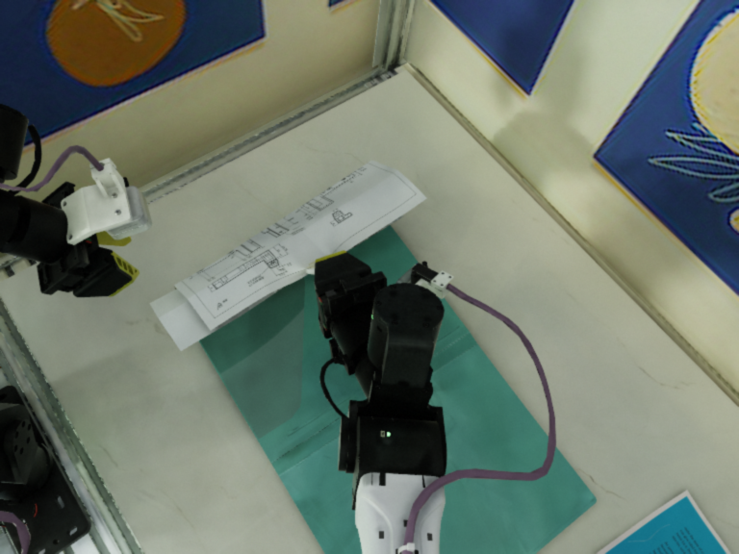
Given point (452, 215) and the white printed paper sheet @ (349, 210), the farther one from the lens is point (452, 215).
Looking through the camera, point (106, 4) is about 26.1 inches away.
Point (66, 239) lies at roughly 23.3 inches from the camera.
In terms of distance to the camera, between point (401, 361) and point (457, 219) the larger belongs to point (457, 219).
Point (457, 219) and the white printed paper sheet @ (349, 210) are 9.7 inches apart.
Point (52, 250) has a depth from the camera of 23.1 inches.
